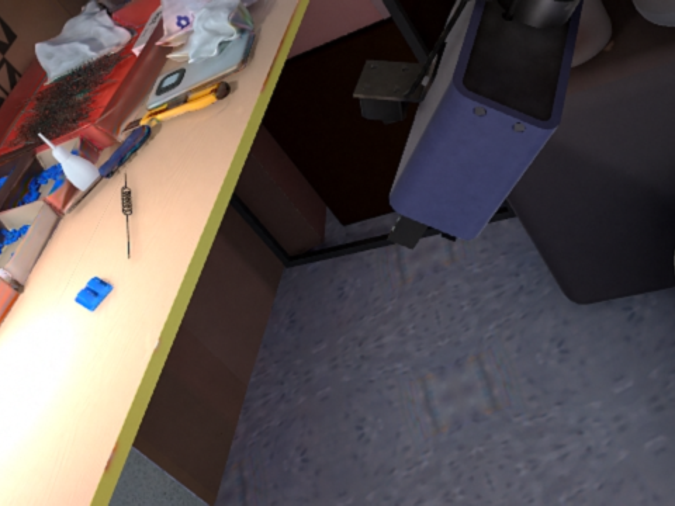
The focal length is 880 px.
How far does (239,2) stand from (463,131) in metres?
0.878

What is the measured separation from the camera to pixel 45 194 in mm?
1189

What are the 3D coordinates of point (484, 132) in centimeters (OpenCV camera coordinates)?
(5.9, -4.8, 35.4)

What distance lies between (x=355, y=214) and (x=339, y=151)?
0.193 metres

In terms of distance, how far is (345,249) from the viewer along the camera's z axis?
1957 mm

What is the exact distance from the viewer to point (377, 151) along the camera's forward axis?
1.842m

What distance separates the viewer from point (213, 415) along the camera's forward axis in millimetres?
1741

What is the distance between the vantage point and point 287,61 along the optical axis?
5.670 feet

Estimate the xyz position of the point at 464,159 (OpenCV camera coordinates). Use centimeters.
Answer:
(5.4, -3.9, 36.9)

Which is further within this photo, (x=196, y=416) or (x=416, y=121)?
(x=196, y=416)

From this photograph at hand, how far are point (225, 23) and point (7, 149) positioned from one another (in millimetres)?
468

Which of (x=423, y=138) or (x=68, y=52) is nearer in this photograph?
(x=423, y=138)

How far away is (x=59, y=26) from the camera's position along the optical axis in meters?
1.606

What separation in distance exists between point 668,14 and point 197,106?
59.2 cm

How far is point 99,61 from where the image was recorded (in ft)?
4.627

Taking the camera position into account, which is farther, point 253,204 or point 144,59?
point 253,204

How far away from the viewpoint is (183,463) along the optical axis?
163.7cm
